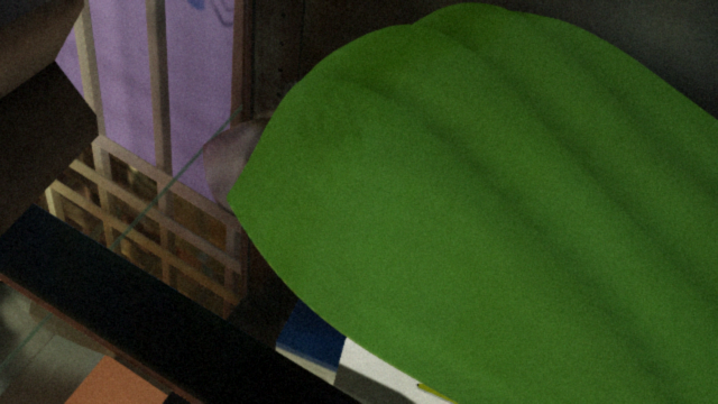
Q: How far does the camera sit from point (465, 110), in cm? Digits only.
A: 21.1
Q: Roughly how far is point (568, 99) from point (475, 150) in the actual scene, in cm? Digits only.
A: 2.9
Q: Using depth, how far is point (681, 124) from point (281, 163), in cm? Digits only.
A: 10.1
